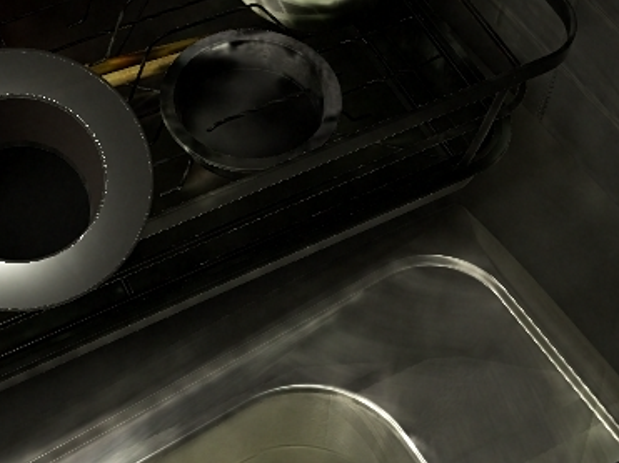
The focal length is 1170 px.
(1) For point (386, 17) and point (112, 373), whose distance to the camera is larger?
Solution: point (386, 17)
(2) Would you say point (601, 47) sits under 1000 mm away from the camera?
Solution: yes
(3) Say whether point (543, 162) sits closer to the lens than the black cup at (241, 89) does.
Solution: no
(4) Say the depth of point (227, 175). (Unit: millimetres) Digits only.
Solution: 469
